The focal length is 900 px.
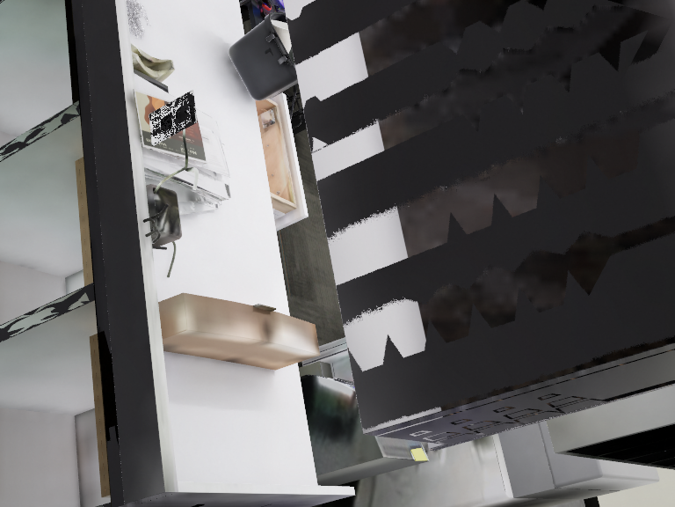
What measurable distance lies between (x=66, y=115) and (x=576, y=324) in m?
1.217

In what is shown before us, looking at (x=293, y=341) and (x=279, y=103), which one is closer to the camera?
(x=293, y=341)

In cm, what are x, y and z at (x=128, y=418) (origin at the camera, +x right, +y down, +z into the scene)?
(-37.7, 29.8, 163.2)

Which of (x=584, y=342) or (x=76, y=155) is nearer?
(x=584, y=342)

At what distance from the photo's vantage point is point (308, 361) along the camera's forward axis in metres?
3.724

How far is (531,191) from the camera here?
1.644 meters

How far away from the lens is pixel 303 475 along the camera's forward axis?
208.4 cm

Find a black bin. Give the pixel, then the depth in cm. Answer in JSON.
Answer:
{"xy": [272, 71], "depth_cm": 238.7}

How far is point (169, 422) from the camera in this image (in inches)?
63.64

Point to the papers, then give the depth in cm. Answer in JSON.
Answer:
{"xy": [215, 155], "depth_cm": 203.8}

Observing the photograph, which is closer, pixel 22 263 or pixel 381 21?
pixel 381 21

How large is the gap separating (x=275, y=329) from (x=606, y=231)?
2.882ft

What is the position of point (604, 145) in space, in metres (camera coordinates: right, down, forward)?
(0.469, -0.189, 1.588)

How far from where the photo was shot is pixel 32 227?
235.9 cm

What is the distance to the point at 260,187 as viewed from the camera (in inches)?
93.26

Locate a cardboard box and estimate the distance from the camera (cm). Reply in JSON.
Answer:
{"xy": [291, 341], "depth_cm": 197.7}

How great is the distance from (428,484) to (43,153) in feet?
6.382

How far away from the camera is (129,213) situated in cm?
175.3

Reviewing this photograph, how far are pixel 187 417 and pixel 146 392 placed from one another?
8.28 inches

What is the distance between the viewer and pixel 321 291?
422.2 centimetres
